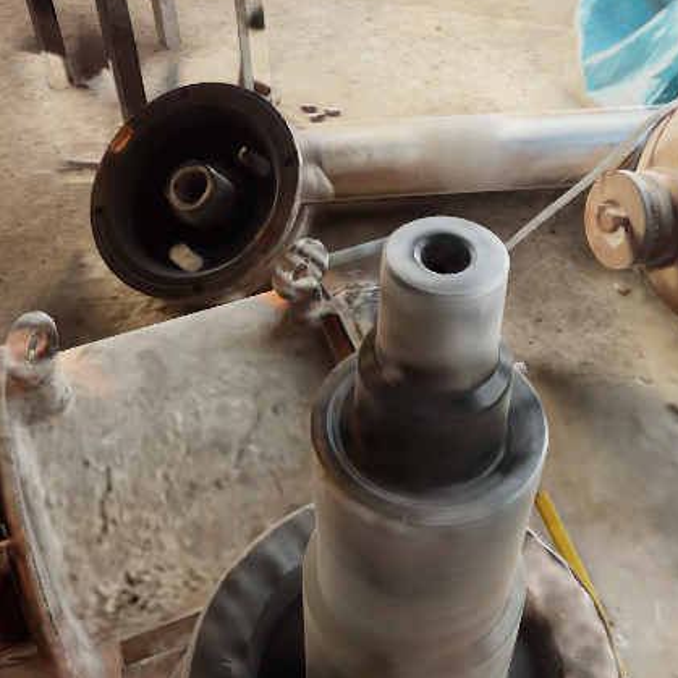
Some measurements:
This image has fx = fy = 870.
straight-line distance the grey cylindrical rotor at pixel (410, 615) to the spot at (568, 125): 41.4 inches.
straight-line distance the spot at (567, 148) to the motor casing at pixel (33, 502): 32.0 inches.
straight-line distance the dark round metal flange at pixel (214, 199) to the spot at (664, 283): 20.4 inches.
straight-line distance the spot at (605, 60) to the spot at (89, 609): 41.9 inches.
straight-line distance the spot at (86, 652) to the spot at (292, 576): 16.8 inches.
the dark round metal flange at pixel (214, 199) z-depth: 38.9 inches.
the motor casing at pixel (33, 502) depth estimate: 21.3 inches.
farthest of the grey cylindrical rotor at pixel (410, 615) and the spot at (568, 125): The spot at (568, 125).
